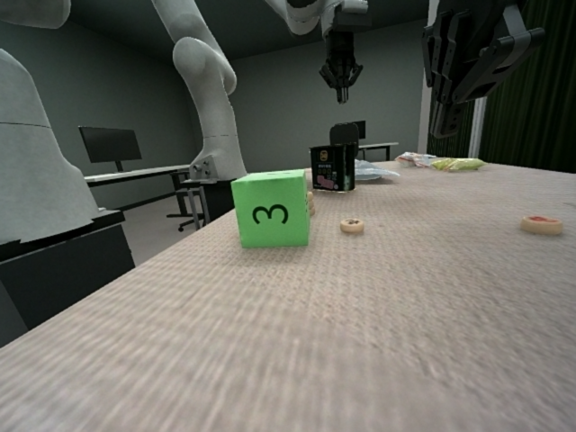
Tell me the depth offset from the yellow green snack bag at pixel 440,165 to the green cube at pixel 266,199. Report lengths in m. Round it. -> -0.37
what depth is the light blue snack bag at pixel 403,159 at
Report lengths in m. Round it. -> 0.67
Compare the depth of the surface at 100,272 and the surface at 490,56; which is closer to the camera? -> surface at 490,56
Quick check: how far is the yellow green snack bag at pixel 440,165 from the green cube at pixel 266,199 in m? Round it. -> 0.57
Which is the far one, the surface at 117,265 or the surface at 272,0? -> surface at 272,0
